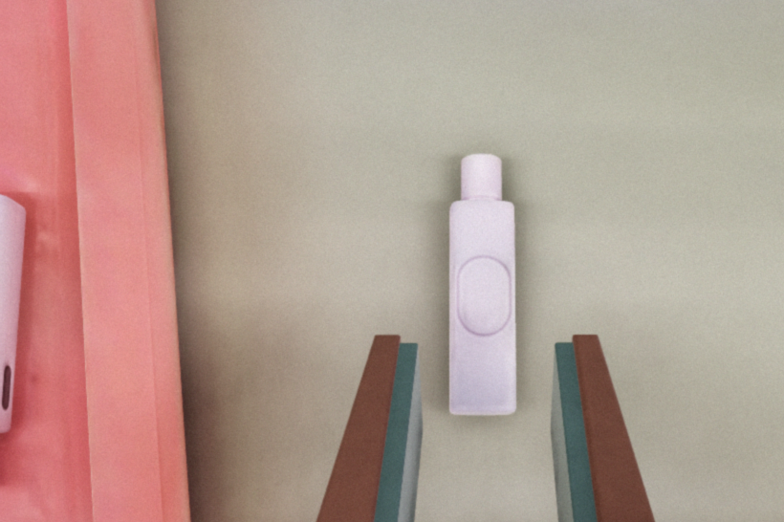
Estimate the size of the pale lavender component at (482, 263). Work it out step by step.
Physical size ≈ 5.7 cm
Edge pixels: (482, 153), (482, 414)
Size in the image = 414 − 153 = 261 px
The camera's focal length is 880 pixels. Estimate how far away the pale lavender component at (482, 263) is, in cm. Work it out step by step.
Depth = focal length × physical size ÷ size in the image = 880 × 5.7 ÷ 261 = 19.2 cm
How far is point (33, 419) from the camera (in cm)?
17.5
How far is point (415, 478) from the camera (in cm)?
14.1
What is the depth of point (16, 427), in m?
0.17
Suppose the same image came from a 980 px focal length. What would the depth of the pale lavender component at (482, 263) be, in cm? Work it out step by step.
Depth = focal length × physical size ÷ size in the image = 980 × 5.7 ÷ 261 = 21.4 cm
